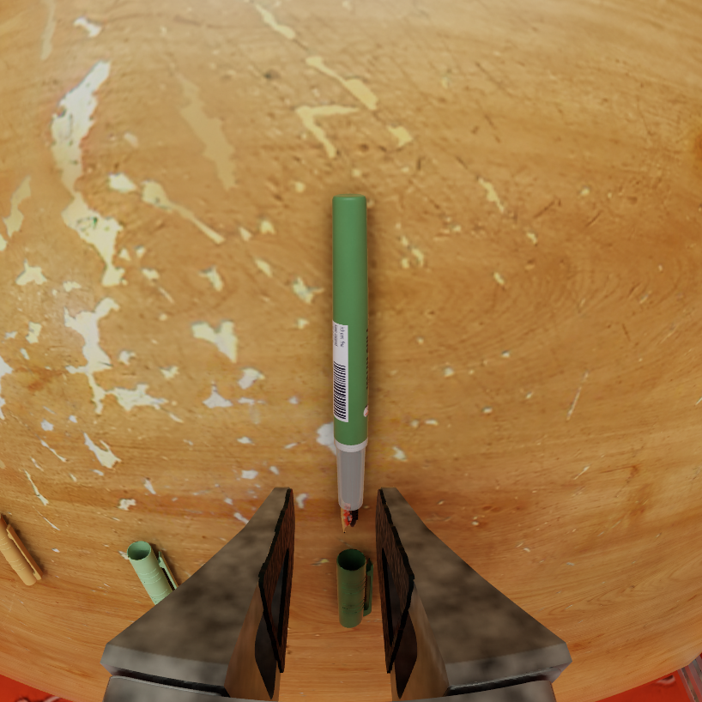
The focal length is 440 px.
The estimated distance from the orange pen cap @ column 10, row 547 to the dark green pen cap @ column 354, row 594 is 19.3 cm.
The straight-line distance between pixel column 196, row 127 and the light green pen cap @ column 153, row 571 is 19.2 cm.
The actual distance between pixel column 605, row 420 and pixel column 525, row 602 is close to 13.7 cm.
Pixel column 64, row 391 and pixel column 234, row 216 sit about 9.8 cm from each other.
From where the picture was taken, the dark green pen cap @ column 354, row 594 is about 18.3 cm away.
